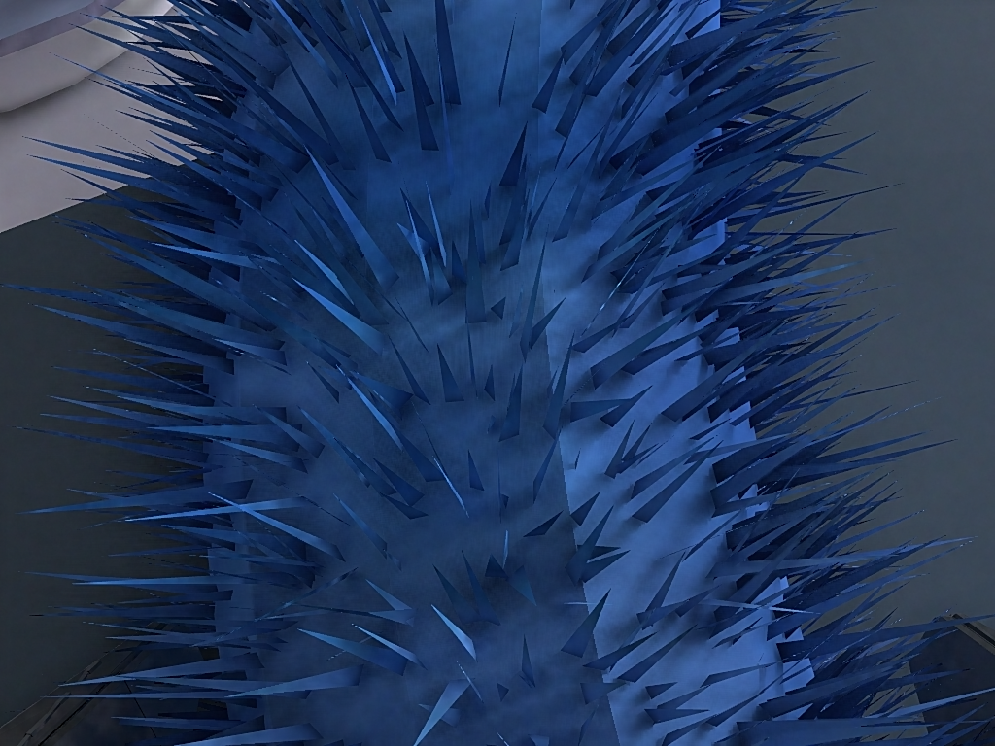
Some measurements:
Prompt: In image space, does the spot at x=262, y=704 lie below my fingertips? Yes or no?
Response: Yes

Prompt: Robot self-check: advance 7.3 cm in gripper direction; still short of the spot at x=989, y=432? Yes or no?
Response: No

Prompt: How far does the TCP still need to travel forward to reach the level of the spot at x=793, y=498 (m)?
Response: 0.037 m

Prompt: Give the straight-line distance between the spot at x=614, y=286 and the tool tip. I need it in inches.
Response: 1.6 in

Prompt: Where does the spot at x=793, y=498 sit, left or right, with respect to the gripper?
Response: Right

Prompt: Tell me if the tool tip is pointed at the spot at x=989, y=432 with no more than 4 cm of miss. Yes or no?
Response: No

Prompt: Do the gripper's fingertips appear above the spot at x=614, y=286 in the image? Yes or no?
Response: No

